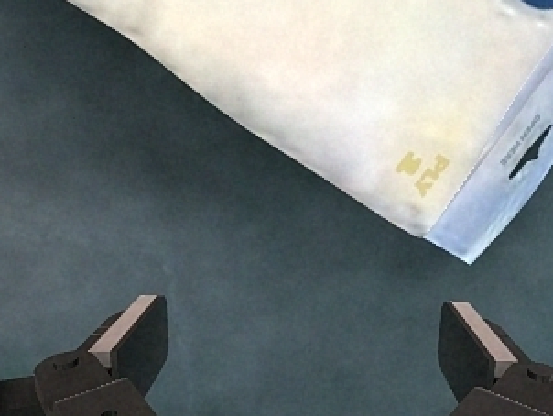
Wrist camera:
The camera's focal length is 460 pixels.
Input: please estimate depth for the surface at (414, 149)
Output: ~13.6 cm.
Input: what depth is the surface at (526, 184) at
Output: ~18.8 cm.
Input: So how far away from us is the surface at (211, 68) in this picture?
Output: ~13.9 cm.
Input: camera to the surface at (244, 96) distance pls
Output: ~14.0 cm.
